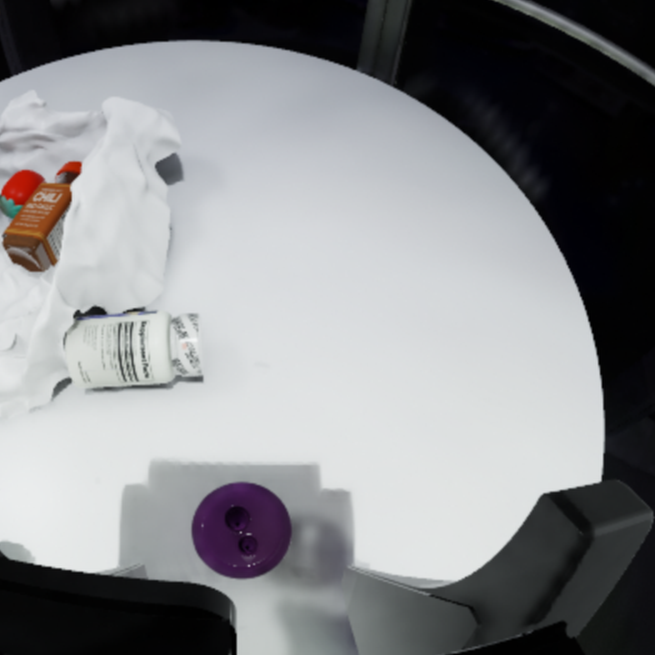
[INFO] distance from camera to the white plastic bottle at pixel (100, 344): 22 centimetres
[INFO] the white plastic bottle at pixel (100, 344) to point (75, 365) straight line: 2 centimetres
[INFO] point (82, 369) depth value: 22 centimetres
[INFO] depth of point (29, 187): 30 centimetres
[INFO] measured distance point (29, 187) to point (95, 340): 20 centimetres
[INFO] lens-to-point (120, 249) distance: 26 centimetres
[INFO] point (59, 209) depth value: 28 centimetres
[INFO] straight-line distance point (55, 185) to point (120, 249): 11 centimetres
